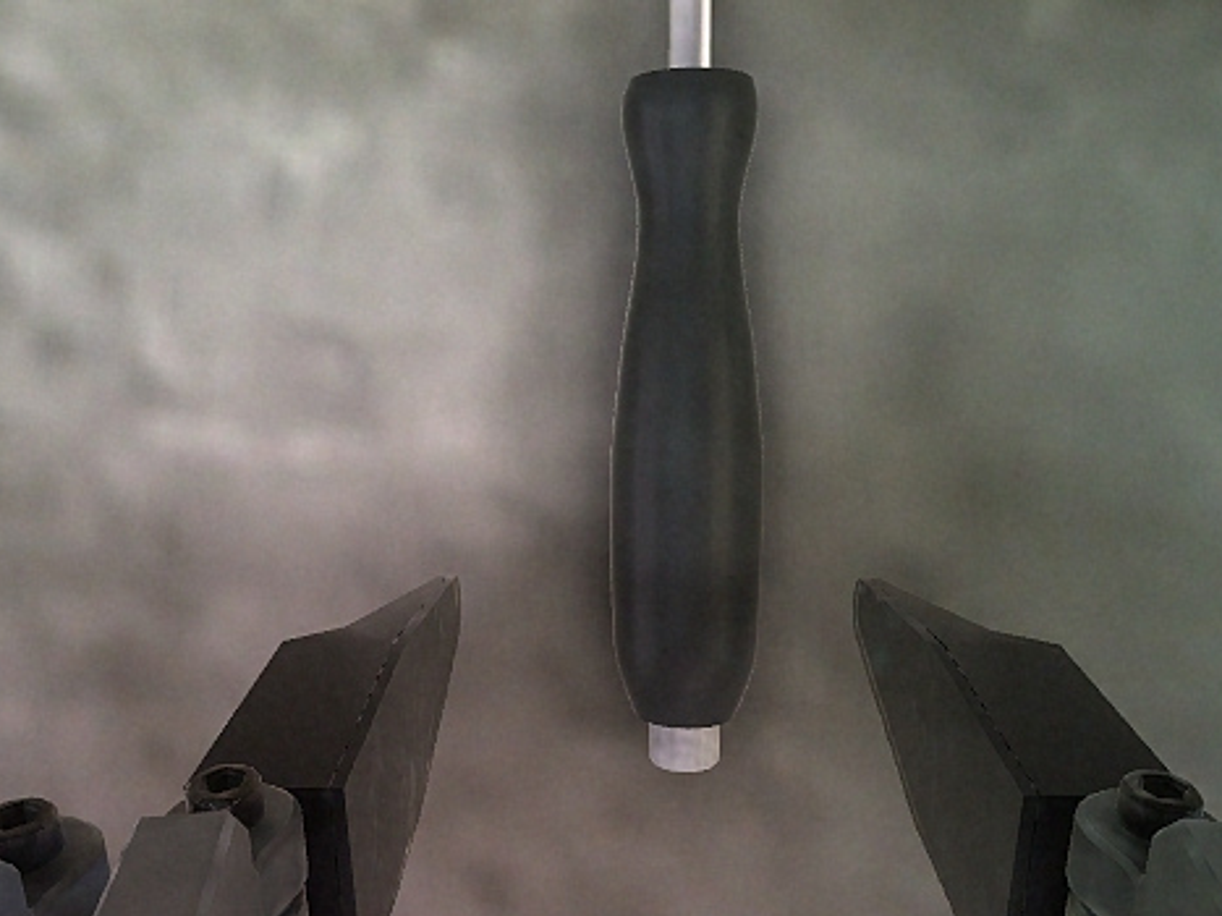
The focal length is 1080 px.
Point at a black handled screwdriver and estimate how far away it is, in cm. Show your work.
Pixel: (689, 153)
Edge pixels: (617, 386), (758, 386)
Apparent size = 758 − 617 = 141 px
Physical size ≈ 1.9 cm
Distance = focal length × physical size / apparent size = 1080 × 1.9 / 141 = 14.6 cm
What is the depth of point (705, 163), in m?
0.140
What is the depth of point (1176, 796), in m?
0.075
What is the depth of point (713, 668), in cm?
14.8
